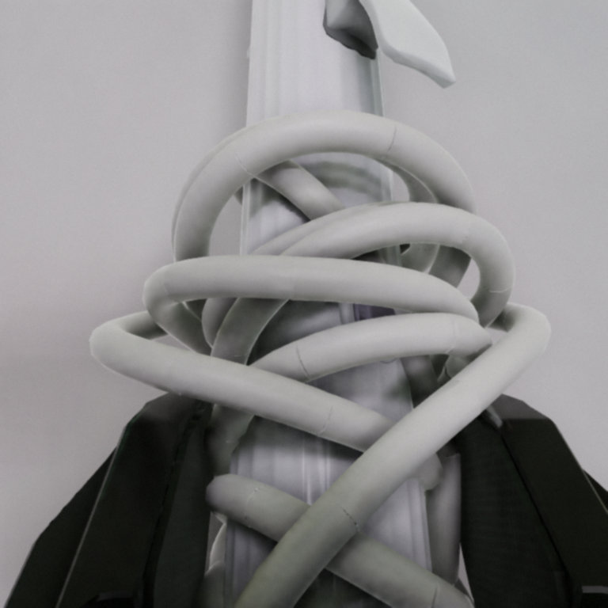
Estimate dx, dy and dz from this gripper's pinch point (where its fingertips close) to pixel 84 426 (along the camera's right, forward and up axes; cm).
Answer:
(-5.5, 3.0, -1.1)

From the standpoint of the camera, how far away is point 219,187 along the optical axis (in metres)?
0.08

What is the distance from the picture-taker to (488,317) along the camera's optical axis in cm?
10.3

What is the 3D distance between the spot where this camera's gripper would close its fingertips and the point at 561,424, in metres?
0.07

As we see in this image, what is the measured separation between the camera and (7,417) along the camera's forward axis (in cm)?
14.0

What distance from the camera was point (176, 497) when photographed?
0.07 metres

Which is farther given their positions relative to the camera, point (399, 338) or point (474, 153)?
point (474, 153)

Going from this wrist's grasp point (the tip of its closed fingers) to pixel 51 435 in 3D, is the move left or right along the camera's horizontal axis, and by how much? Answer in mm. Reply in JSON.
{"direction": "left", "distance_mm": 62}

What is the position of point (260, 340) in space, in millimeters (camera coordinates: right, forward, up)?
(-6, 90, -5)

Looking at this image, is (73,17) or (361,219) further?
(73,17)

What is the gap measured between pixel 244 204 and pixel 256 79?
0.093 ft

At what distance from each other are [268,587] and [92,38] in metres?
0.17

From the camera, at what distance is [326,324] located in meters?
0.09

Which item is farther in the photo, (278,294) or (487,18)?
(487,18)

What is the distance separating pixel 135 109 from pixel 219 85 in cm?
2.5

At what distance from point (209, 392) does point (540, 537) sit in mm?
38

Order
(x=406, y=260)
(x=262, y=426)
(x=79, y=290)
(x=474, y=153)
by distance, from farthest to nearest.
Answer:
(x=474, y=153) → (x=79, y=290) → (x=406, y=260) → (x=262, y=426)

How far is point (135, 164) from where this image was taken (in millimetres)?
167

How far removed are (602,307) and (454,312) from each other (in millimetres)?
98

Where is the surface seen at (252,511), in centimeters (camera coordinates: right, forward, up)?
(-0.6, 7.0, -2.4)

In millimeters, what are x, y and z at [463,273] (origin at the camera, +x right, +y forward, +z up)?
(25, 97, 5)

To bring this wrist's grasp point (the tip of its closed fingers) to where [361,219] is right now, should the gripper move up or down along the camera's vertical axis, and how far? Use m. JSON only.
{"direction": "up", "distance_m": 0.027}

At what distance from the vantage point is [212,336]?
0.10 meters

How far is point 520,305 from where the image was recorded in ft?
0.34

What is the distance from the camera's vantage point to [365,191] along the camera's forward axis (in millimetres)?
102

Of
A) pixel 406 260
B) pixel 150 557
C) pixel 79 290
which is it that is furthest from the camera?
pixel 79 290
